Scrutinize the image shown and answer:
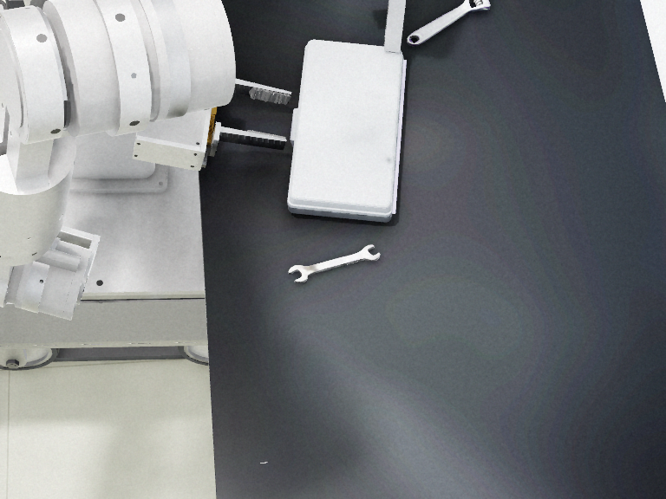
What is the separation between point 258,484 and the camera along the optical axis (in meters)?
1.587

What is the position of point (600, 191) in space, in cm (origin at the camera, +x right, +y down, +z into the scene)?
(33.0, -7.2, 179.9)

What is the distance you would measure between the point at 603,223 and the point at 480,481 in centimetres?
37.4

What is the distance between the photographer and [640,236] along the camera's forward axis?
1.770m

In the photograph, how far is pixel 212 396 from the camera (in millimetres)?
1635

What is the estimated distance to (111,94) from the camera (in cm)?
115.2

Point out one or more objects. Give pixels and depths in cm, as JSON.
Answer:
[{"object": "silver adjustable wrench", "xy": [434, 29], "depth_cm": 190.5}, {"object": "grey tool case", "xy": [351, 137], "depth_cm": 177.4}, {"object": "silver open end wrench", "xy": [349, 260], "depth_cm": 172.6}]

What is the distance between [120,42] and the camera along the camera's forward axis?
114.1cm

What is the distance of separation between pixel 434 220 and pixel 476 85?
21.3 cm

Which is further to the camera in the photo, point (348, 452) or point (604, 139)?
point (604, 139)

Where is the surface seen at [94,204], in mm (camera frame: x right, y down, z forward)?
(-343, -64, 2105)

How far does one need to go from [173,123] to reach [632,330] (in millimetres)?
593

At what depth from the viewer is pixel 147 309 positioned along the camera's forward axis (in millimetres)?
2080

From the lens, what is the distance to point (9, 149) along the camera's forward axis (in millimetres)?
1256

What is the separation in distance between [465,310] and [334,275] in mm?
159

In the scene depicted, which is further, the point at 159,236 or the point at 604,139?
the point at 159,236

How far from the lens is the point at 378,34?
1.902 metres

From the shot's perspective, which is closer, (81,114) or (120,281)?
(81,114)
